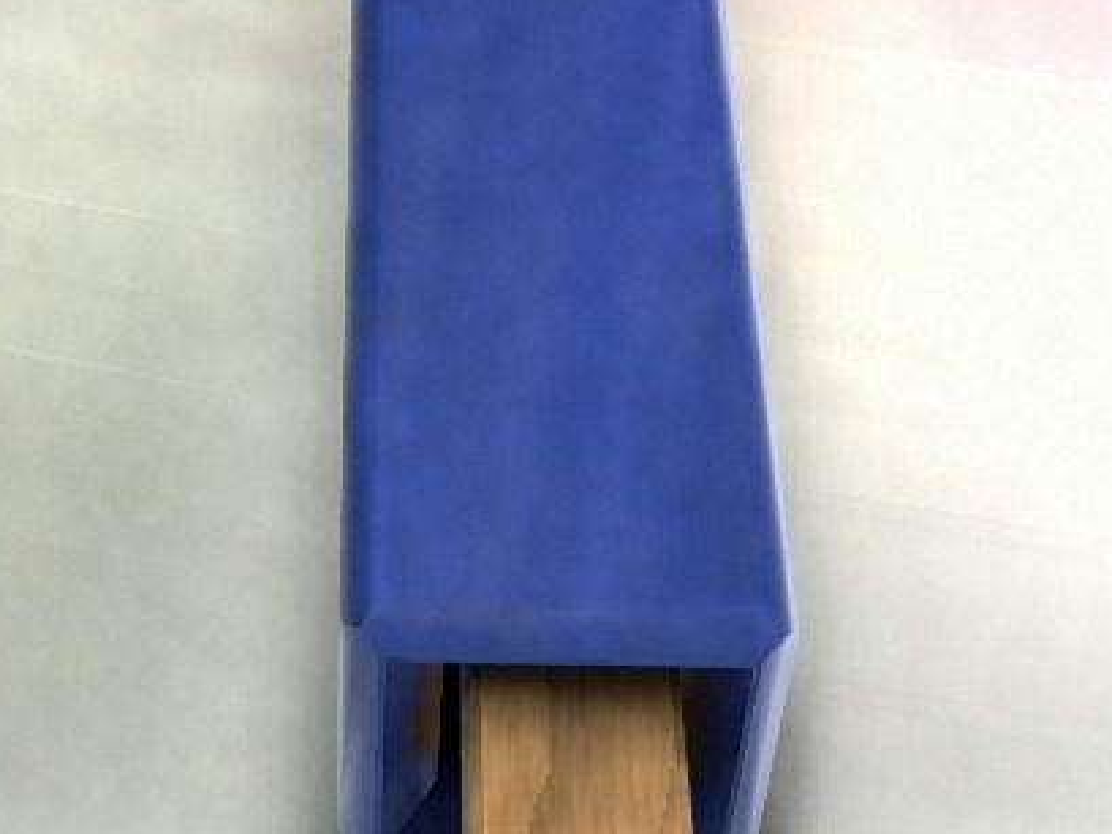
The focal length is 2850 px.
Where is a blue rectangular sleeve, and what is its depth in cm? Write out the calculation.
Location: (569, 44)
Endpoints: (345, 335), (763, 335)
Size in the image = 763 - 345 = 418 px
Physical size ≈ 3.4 cm
Depth = focal length · physical size / size in the image = 2850 · 3.4 / 418 = 23.2 cm
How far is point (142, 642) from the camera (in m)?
0.249
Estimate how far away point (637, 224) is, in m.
0.236
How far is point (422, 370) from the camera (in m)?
0.225
